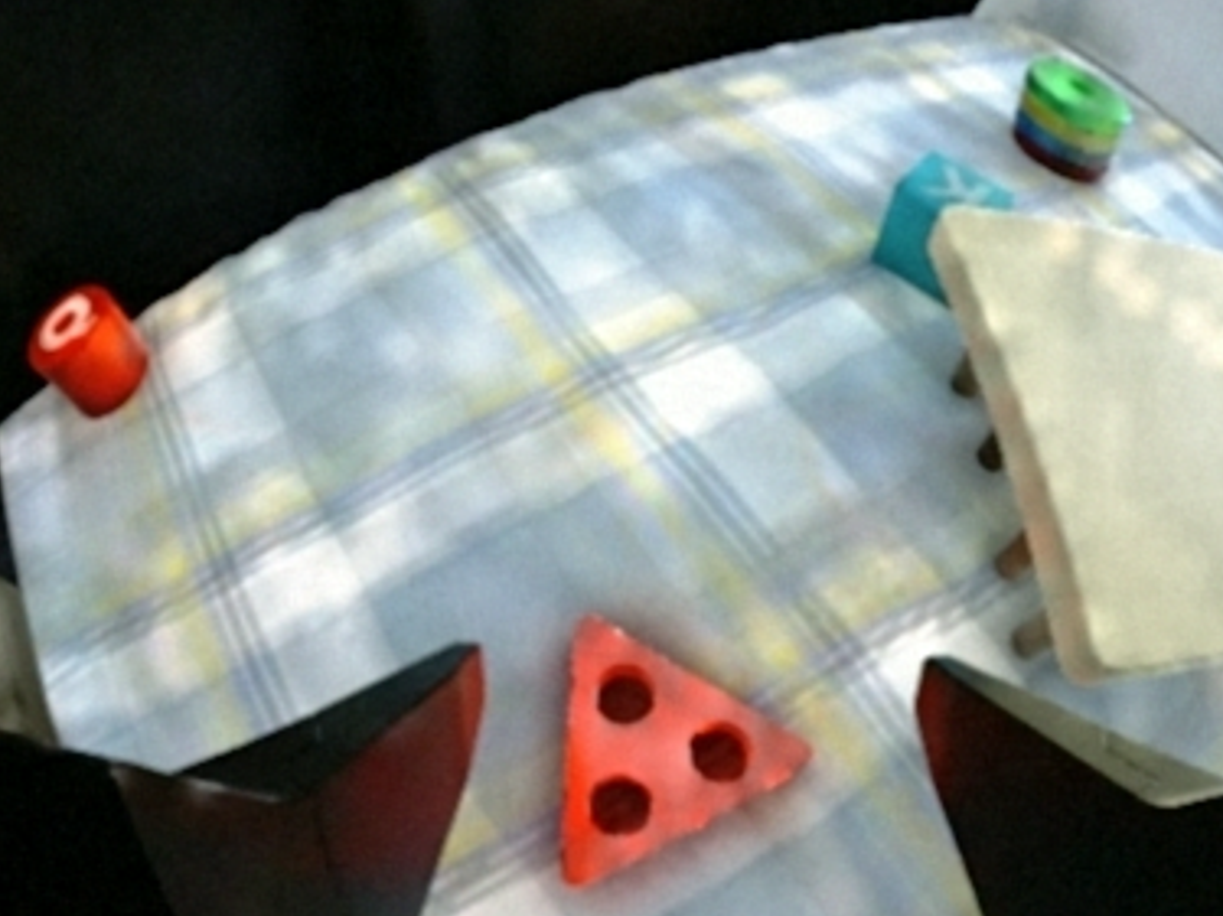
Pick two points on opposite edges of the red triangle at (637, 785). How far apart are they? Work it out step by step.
Real size ≈ 4.6 cm
Endpoints: (579, 886), (700, 679)
Size in pixels = √((700 − 579)² + (886 − 679)²) = 240 px
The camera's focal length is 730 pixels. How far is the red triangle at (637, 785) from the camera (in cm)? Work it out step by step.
Distance from the camera = focal length × real size ÷ size in pixels = 730 × 4.6 ÷ 240 = 14.0 cm
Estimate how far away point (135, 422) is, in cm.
17.3
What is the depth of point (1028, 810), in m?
0.08
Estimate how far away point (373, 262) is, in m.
0.20
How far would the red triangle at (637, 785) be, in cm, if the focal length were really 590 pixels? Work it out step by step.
Distance from the camera = focal length × real size ÷ size in pixels = 590 × 4.6 ÷ 240 = 11.3 cm
